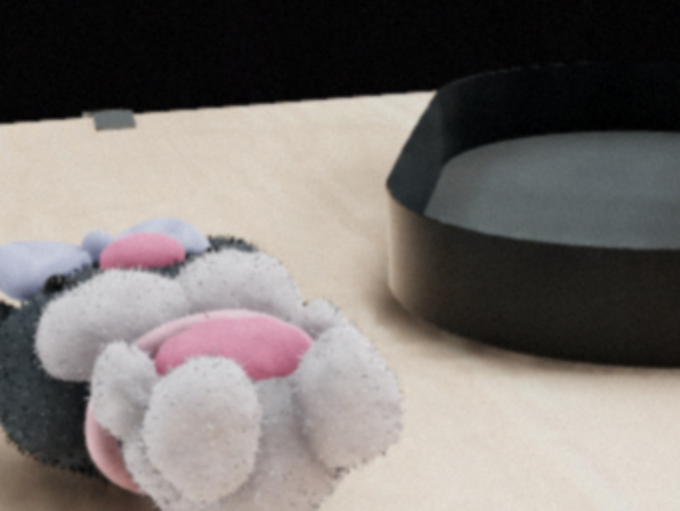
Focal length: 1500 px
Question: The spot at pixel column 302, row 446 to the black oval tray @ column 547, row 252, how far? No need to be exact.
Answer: Straight line: 13 cm.

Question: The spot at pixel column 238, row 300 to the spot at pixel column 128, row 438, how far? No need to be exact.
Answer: About 4 cm, straight-line.

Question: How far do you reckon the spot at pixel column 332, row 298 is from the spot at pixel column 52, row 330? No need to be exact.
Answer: 16 cm

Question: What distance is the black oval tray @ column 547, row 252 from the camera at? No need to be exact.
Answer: That's 39 cm.

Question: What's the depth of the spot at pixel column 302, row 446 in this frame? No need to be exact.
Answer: Its depth is about 29 cm.

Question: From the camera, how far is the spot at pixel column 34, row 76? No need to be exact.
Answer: Roughly 156 cm.

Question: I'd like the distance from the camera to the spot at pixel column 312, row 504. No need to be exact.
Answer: Roughly 29 cm from the viewpoint.

